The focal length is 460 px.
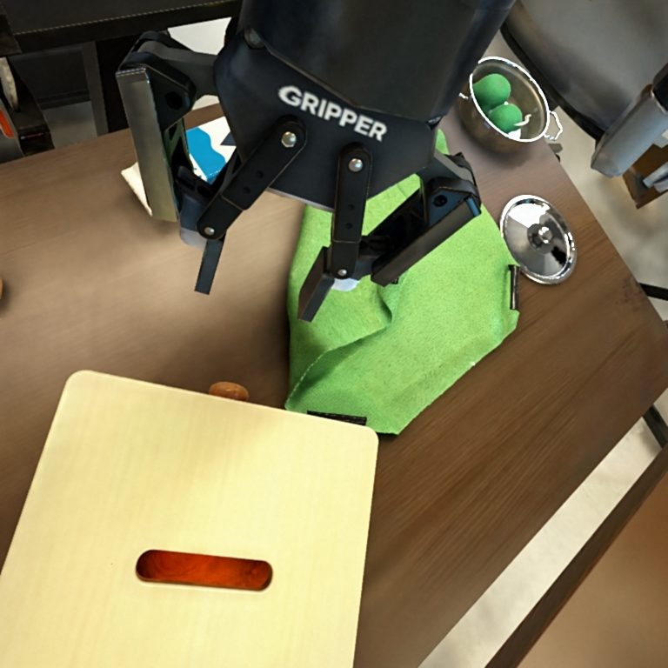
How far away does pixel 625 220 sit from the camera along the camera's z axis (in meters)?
1.686

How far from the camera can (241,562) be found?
23.1cm

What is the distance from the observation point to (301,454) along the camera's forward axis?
222 millimetres

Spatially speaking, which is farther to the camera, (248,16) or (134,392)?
(134,392)

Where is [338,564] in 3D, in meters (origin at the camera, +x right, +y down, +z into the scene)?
(0.002, 0.108, 0.215)

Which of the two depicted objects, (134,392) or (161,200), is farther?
(134,392)

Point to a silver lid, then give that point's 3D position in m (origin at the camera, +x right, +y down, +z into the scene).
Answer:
(520, 228), at (0.190, -0.107, 0.468)

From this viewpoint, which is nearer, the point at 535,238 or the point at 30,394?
the point at 30,394

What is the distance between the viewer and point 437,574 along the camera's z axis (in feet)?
1.139

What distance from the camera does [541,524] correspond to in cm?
39.1

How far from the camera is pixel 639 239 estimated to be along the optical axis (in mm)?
1684

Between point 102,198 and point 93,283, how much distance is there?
65 mm

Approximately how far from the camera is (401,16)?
4.47 inches

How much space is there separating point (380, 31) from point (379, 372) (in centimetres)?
27.9

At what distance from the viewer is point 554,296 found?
18.31 inches

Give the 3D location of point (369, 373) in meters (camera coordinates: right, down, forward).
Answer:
(0.028, 0.032, 0.367)

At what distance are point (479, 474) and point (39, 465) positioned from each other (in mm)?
316

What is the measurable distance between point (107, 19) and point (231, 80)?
0.922 ft
